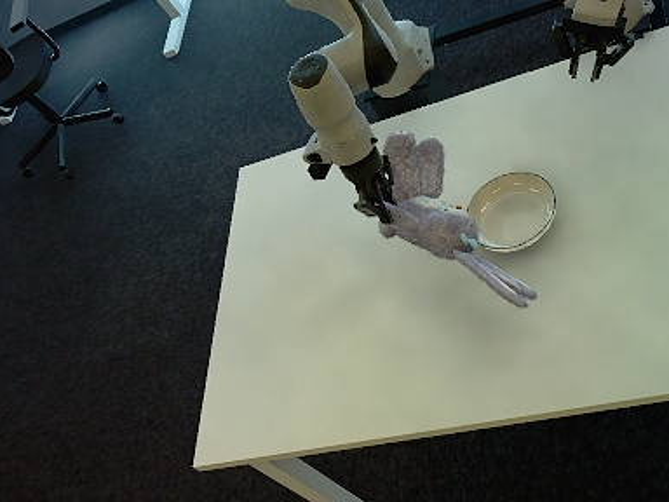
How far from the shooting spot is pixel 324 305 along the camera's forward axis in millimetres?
1676

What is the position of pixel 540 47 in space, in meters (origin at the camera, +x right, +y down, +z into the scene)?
(0.745, -0.732, 2.847)

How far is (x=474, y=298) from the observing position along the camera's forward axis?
4.931ft

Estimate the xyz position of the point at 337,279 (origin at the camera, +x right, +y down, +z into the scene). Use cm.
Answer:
(0.6, 6.2, 169.9)

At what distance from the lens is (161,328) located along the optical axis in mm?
3029

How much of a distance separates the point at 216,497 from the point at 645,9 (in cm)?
183.4

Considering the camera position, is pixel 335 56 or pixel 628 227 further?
pixel 628 227

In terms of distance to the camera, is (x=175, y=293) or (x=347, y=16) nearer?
(x=347, y=16)

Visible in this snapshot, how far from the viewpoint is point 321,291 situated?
1702mm

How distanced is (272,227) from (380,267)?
1.139ft

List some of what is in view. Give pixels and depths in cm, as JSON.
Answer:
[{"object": "white plate", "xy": [521, 203], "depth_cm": 156.2}, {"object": "purple rabbit doll", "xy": [453, 237], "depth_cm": 140.1}]

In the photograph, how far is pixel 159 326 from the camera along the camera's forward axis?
9.971 feet

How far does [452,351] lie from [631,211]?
0.415 m

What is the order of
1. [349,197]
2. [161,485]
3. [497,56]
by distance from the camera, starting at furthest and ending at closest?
[497,56]
[161,485]
[349,197]

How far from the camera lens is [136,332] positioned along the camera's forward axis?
308.6cm

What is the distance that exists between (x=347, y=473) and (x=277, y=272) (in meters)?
0.801

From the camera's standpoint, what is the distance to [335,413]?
1.517 m

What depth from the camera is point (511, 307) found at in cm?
145.4
